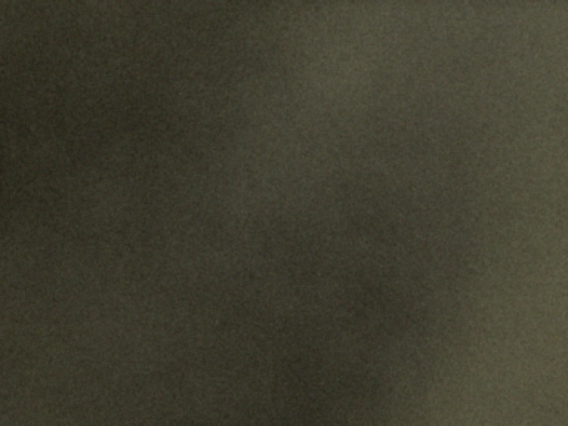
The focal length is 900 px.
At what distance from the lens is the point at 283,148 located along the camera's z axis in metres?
0.209

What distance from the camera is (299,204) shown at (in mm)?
212

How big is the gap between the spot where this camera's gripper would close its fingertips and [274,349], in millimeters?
124

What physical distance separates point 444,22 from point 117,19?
73 millimetres

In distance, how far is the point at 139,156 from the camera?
210mm

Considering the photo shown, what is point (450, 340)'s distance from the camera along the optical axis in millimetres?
220

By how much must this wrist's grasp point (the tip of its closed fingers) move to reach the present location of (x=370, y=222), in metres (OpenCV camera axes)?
(0.019, -0.026, 0.116)

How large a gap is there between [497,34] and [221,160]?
6.9 centimetres

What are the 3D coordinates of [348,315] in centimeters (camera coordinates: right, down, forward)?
(1.6, 2.5, 21.8)

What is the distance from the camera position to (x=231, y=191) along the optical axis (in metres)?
0.212

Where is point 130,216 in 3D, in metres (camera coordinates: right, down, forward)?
(-0.036, 0.001, 0.213)

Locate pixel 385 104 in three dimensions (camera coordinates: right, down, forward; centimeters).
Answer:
(2.3, -2.5, 20.7)

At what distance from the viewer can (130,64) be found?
20.5 centimetres

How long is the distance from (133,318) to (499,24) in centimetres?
11.0

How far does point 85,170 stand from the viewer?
211 mm

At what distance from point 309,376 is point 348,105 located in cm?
6.7

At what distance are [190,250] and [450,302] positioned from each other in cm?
6.4

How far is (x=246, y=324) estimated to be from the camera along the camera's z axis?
0.719 ft

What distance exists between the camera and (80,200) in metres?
0.212

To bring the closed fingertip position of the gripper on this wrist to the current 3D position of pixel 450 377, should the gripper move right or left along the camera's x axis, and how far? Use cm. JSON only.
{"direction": "right", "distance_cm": 4.0}
